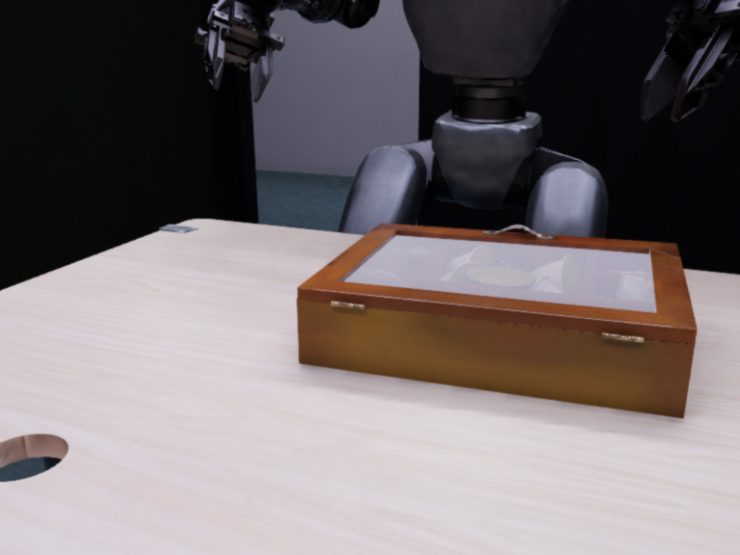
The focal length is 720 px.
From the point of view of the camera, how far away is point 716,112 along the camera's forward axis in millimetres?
1962

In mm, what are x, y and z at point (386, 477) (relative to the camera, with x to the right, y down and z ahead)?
(9, 108, 390)

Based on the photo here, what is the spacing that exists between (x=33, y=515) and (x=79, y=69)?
66.74 inches

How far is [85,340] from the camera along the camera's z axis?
0.57 m

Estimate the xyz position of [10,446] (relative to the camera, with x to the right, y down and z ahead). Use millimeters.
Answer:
(-215, 101, 431)

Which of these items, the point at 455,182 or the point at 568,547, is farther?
the point at 455,182

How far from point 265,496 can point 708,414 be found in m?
0.28

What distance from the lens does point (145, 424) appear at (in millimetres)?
445

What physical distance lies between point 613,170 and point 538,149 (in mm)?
1280

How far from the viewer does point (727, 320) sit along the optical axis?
1.969 feet

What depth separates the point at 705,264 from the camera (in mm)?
2090

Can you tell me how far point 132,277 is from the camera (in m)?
0.72

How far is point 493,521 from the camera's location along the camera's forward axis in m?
0.35

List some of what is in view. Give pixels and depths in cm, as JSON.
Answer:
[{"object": "brown wooden compartment box", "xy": [576, 347], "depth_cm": 45.3}]

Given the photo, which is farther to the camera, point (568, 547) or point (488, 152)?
point (488, 152)

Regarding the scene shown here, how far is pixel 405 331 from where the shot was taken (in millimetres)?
488

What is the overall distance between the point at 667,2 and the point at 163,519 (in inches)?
78.30

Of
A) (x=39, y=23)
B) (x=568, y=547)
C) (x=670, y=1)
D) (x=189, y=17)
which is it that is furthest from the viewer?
(x=189, y=17)
